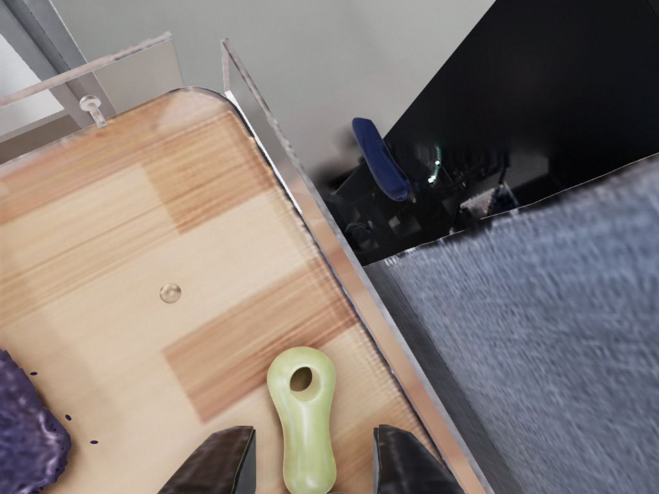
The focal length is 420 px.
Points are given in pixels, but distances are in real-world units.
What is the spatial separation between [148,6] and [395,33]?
1.417ft

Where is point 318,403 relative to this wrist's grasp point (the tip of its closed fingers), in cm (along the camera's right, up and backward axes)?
(0.1, 1.7, 0.0)

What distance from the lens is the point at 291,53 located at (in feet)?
2.42

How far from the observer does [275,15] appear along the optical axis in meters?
0.74

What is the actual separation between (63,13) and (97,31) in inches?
2.21

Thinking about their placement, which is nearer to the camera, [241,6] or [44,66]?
[44,66]

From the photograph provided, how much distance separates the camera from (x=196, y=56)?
70.2 cm

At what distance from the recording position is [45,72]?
346mm

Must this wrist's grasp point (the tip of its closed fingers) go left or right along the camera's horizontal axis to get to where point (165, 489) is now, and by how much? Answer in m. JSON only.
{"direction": "left", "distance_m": 0.033}

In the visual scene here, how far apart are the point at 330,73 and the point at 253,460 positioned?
0.73m

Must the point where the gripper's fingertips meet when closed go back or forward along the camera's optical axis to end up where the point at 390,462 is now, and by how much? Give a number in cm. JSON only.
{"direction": "back", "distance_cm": 2.6}

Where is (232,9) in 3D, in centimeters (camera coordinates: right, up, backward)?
(-16.8, 40.9, -72.8)

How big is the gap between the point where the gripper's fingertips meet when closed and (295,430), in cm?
1.1

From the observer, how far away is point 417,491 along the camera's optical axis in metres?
0.09

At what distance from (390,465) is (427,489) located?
12mm

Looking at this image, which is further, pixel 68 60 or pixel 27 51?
pixel 68 60

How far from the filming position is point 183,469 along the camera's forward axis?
0.10 meters

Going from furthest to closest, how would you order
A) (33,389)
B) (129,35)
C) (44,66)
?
(129,35)
(44,66)
(33,389)

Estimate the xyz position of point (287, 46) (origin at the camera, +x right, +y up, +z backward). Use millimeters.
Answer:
(-73, 351, -739)

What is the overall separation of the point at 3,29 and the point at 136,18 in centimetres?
46.8

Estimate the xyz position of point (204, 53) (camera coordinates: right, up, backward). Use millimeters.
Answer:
(-208, 325, -706)

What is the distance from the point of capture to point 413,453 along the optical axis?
11.1cm

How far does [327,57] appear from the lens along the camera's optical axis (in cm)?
75.2

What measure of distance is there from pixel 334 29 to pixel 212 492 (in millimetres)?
805

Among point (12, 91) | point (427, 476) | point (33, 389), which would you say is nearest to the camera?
point (427, 476)

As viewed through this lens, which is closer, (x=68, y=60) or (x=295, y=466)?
(x=295, y=466)

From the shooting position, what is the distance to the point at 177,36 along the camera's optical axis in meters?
0.70
